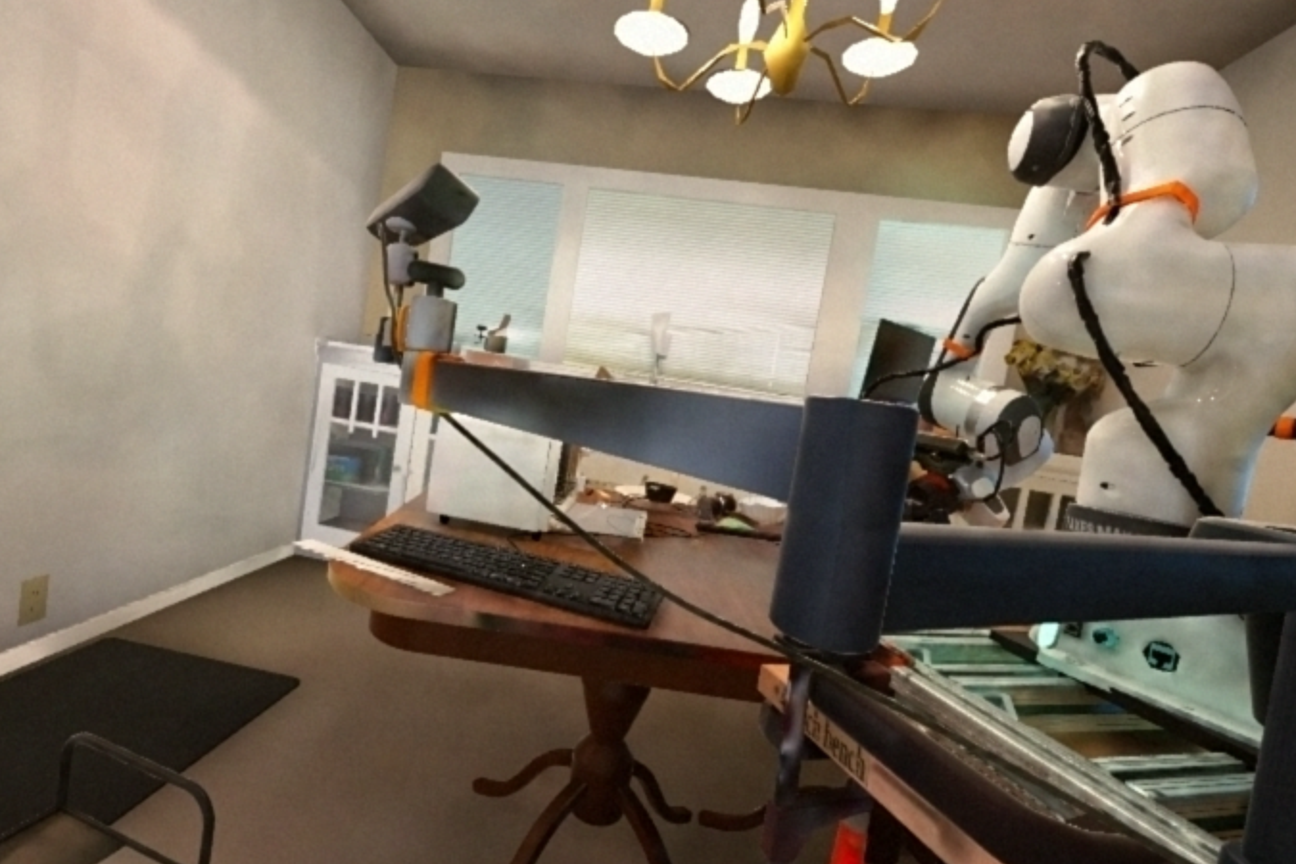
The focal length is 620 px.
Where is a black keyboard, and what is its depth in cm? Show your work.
Location: (461, 563)
Edges: (364, 535), (658, 609)
Apparent size = sqrt((658 - 364)^2 + (609 - 535)^2) = 303 px
Real size ≈ 45.0 cm
Distance = focal length * real size / apparent size = 620 * 45.0 / 303 = 92.1 cm
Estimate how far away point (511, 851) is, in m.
1.408
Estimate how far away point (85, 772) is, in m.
1.433
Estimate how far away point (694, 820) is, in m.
1.604
